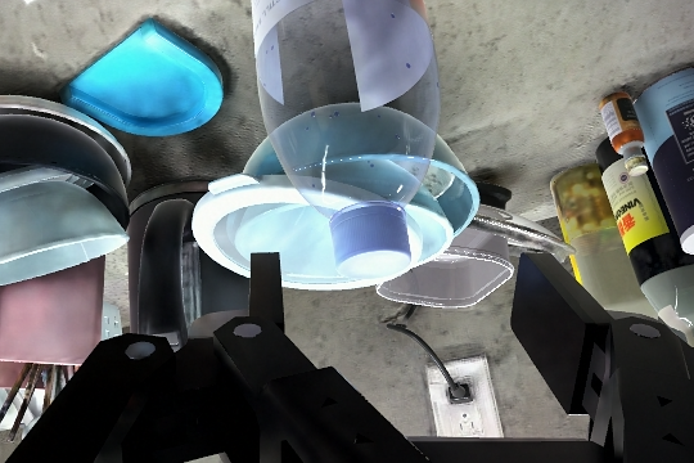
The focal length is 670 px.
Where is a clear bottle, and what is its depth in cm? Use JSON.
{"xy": [369, 126], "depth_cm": 25.4}
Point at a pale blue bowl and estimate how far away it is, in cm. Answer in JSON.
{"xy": [68, 225], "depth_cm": 50.7}
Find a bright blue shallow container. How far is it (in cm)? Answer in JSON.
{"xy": [144, 79], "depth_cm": 53.0}
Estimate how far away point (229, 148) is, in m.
0.630
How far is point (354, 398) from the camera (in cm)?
9.5
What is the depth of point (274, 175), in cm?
48.4
